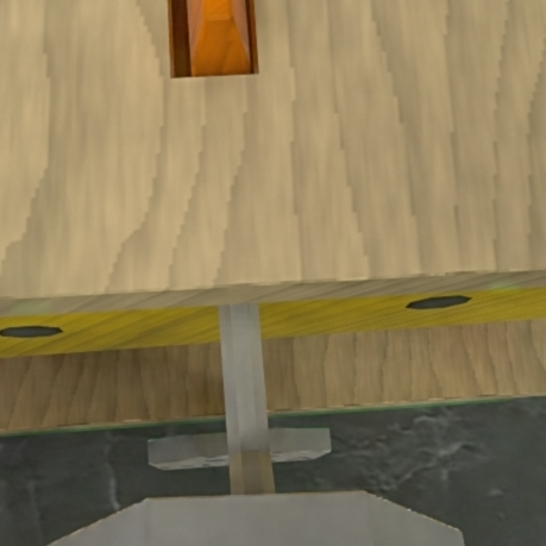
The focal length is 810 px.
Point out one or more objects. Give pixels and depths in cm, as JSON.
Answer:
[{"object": "orange divider", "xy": [213, 8], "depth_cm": 6.3}]

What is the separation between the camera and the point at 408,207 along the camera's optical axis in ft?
0.215

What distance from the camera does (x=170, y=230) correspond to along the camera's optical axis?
0.211 ft

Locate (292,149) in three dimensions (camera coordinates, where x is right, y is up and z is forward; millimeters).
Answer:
(2, 10, 66)

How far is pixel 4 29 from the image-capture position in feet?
0.222

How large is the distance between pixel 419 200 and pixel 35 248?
3.1 cm

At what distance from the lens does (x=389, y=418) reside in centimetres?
25.0

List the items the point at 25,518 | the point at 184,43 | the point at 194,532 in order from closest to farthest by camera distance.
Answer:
1. the point at 194,532
2. the point at 184,43
3. the point at 25,518

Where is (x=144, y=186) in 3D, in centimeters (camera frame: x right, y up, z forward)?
(-1.0, 0.7, 6.5)

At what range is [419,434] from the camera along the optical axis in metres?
0.249

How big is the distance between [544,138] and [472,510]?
19.7 cm

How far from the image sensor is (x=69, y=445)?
0.243 metres

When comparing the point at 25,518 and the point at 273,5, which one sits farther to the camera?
the point at 25,518

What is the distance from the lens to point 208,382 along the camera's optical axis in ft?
0.497

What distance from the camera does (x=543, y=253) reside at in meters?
0.065

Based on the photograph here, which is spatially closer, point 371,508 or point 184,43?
point 371,508

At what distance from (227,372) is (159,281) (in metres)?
0.019

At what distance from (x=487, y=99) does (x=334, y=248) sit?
18 mm
